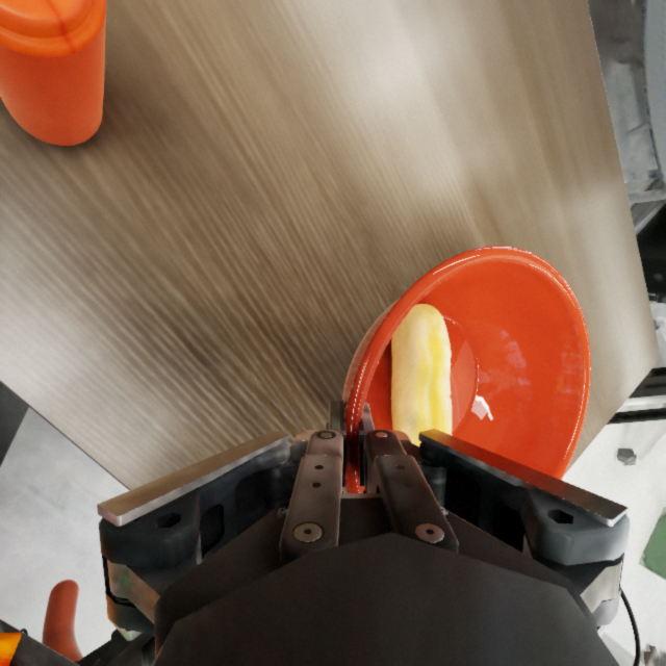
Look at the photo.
### Measure how far the point at (251, 370) and the point at (386, 15) are from each other. Measure in m. Roughly is fine.
Approx. 0.22 m.

### Between the point at (488, 227) and the point at (71, 278), which is at greater depth?
The point at (488, 227).

### What's the camera depth reading for the point at (517, 111)? Measure in m. Roughly is fine.
Approx. 0.29 m.

### Relative to the point at (457, 527), how far back does the point at (251, 370) sit? Measure in m. Roughly is fine.
Approx. 0.14 m.

### is the point at (386, 15) closer than 0.3 m to the camera
Reply YES or NO.
YES.

